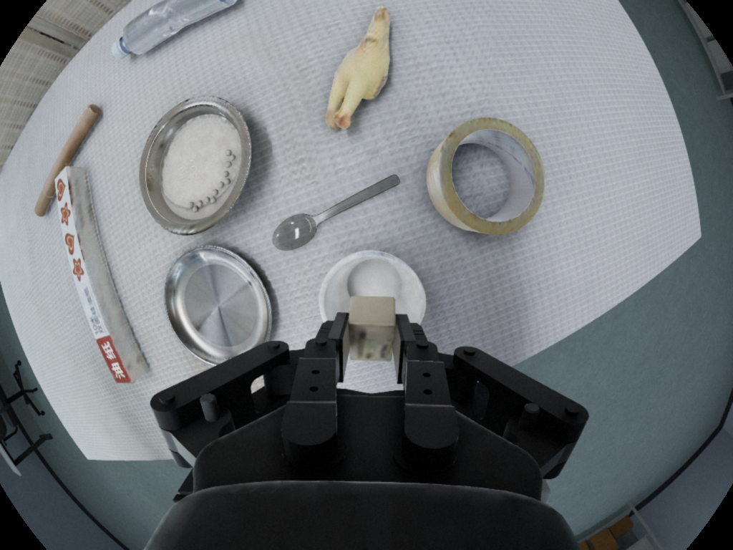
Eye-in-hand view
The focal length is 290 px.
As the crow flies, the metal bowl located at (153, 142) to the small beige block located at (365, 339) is 11.3 inches.
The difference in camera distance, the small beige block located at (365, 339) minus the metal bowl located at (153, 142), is -2.8 inches.
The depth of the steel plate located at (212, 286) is 11.4 inches.
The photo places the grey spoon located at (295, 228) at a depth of 10.8 inches.
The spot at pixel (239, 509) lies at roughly 0.8 inches from the camera.
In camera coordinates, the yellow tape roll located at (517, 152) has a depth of 8.6 inches.
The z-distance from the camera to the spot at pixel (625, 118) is 9.1 inches.
